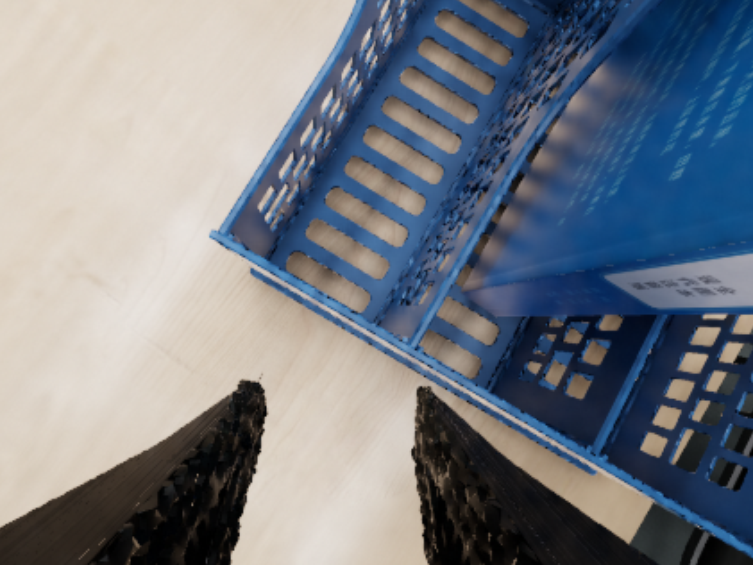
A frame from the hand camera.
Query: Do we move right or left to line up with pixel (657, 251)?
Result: Right.
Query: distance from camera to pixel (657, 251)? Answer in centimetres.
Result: About 8.8 cm.
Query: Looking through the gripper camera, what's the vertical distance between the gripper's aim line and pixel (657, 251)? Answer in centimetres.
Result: Up 4.1 cm.
